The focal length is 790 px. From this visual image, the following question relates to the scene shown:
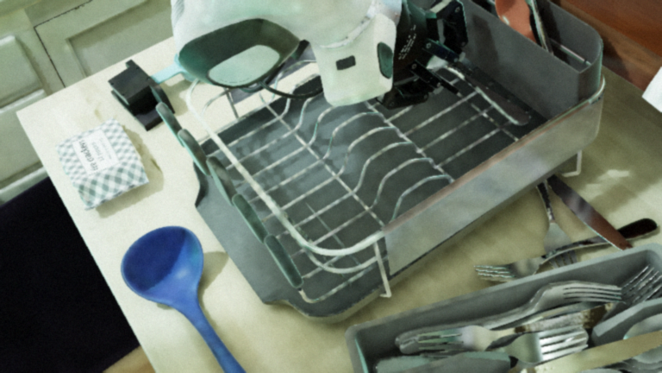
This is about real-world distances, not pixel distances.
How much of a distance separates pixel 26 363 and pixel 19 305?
15.3 cm

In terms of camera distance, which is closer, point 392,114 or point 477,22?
point 477,22

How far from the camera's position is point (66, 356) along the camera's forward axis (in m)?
1.805

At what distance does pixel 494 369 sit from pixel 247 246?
0.963 ft

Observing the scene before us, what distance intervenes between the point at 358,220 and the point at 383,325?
15.3 centimetres

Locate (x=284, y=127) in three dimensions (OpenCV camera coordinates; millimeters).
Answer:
(-57, -72, 963)

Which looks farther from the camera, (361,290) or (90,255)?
(90,255)

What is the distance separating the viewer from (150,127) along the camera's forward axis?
3.351 ft

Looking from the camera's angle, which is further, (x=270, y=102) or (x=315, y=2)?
(x=270, y=102)

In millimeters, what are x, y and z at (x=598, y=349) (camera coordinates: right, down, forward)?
(234, 142, 692)

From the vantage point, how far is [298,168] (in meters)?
0.914

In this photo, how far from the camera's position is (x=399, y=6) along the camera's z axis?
727mm

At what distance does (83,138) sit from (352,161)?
0.342 m

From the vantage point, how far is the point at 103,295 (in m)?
1.801

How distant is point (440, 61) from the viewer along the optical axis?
36.99 inches

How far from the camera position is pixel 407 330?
2.431 feet

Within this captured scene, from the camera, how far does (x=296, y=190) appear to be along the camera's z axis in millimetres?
893

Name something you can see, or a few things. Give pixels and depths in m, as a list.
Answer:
- blue ladle [159,273]: 0.847 m
- fork [432,328]: 0.739 m
